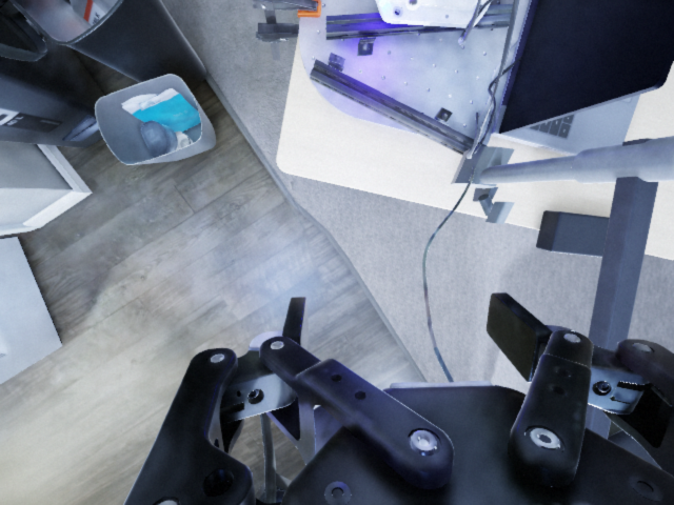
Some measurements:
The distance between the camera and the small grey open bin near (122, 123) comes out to 1.036 m.
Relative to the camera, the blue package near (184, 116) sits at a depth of 1.141 m.
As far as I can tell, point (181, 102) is 1.081 m from the camera.
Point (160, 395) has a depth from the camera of 1.417 m.
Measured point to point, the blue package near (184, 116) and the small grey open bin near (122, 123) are 0.192 m apart.
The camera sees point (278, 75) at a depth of 1.230 m.
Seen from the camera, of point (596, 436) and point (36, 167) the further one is point (36, 167).
